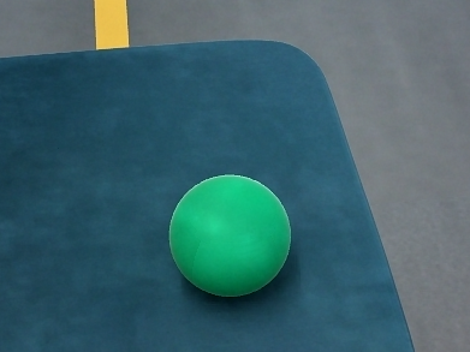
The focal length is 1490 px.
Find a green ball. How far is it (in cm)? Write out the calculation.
Position in the image: (232, 251)
Endpoints: (169, 236), (290, 236)
Size in pixels = 290 − 169 = 121 px
Real size ≈ 6.3 cm
Depth = focal length × real size / size in pixels = 1490 × 6.3 / 121 = 77.6 cm
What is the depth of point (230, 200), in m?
0.753
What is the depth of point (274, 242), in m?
0.756
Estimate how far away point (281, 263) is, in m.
0.768
